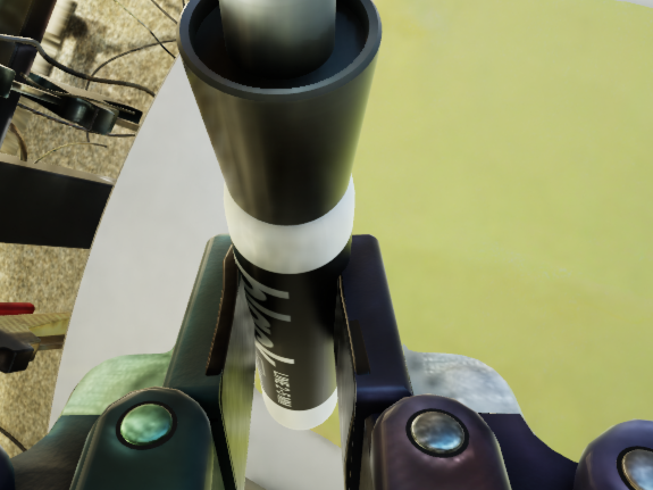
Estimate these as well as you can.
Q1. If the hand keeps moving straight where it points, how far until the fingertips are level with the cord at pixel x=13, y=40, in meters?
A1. approximately 0.364 meters

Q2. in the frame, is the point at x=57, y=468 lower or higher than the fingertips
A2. lower

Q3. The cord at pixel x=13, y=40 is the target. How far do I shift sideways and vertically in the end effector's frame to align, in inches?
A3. 8.5 inches left, 1.5 inches down

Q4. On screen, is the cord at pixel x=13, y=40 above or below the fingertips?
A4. above

